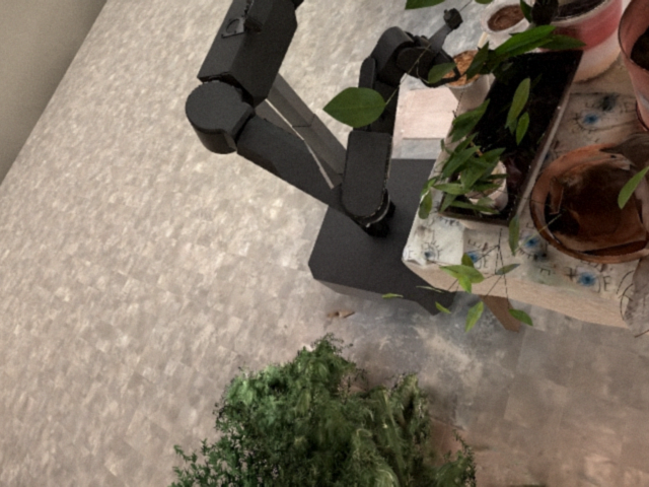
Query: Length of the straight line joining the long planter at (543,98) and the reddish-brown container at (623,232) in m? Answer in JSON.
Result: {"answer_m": 0.347}
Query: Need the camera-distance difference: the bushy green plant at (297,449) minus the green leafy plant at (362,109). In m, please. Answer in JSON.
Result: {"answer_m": 0.358}
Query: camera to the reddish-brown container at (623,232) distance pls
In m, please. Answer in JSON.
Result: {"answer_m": 0.761}
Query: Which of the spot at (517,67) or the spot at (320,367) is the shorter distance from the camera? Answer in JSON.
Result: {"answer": "spot at (517,67)"}
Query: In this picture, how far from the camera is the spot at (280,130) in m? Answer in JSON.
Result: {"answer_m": 0.901}
